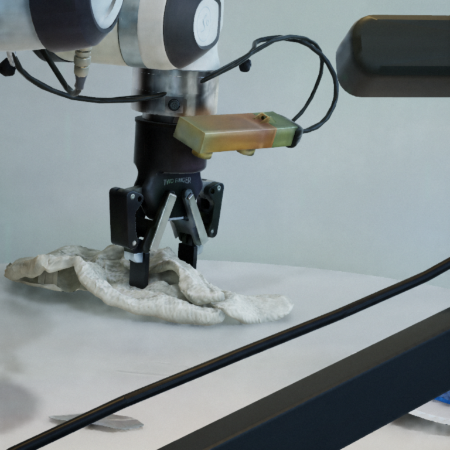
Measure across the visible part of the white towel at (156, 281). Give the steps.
True span ≈ 26.3 cm
Edge pixels: (36, 256), (291, 310)
Apparent span = √((291 − 36)² + (310 − 256)²) = 261 px
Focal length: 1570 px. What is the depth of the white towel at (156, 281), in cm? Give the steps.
Depth = focal length × true span ÷ apparent span = 1570 × 26.3 ÷ 261 = 158.2 cm
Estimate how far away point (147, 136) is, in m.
1.571
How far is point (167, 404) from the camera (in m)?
1.308
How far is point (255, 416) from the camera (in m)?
0.627
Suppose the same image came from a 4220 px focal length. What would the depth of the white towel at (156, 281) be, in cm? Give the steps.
Depth = focal length × true span ÷ apparent span = 4220 × 26.3 ÷ 261 = 425.2 cm
